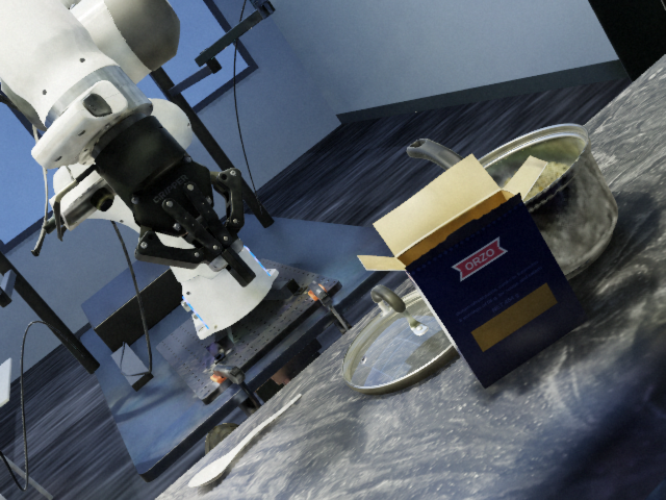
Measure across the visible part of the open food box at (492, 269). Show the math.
Actual span ≈ 17.1 cm
Edge pixels: (432, 180), (545, 347)
Apparent span = √((545 − 432)² + (347 − 180)²) = 202 px
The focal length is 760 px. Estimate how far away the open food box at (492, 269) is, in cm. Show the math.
Distance = focal length × actual span ÷ apparent span = 760 × 17.1 ÷ 202 = 64.3 cm
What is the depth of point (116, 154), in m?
0.671
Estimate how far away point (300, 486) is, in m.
0.694
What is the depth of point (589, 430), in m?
0.536
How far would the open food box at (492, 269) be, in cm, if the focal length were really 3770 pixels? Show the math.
Distance = focal length × actual span ÷ apparent span = 3770 × 17.1 ÷ 202 = 319.1 cm
